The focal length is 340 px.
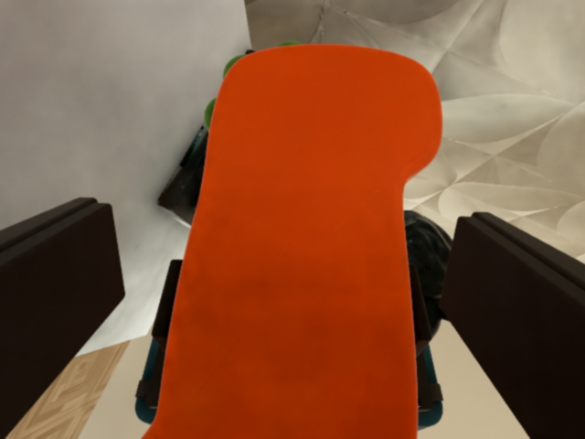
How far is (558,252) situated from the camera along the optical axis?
0.170 feet

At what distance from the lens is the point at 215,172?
0.09 metres

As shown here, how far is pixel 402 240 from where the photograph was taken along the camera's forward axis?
9.2 centimetres

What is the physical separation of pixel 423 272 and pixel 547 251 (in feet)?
0.91

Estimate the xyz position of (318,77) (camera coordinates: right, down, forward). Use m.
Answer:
(0.008, -0.042, 0.100)

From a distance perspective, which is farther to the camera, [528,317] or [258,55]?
[258,55]

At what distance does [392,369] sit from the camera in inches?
3.35

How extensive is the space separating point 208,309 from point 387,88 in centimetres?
8.0

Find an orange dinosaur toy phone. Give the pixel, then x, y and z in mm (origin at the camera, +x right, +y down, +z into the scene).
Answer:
(318, 321), at (7, 26, 87)

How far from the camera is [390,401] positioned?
84mm

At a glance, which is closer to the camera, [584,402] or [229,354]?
[584,402]

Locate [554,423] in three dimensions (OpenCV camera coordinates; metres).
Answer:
(0.034, 0.026, 0.043)

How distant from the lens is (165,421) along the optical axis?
82mm

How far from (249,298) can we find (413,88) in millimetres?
77

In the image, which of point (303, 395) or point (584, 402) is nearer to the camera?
point (584, 402)

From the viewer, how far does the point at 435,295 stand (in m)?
0.32

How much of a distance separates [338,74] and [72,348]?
0.304 ft

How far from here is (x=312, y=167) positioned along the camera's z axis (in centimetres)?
9.5
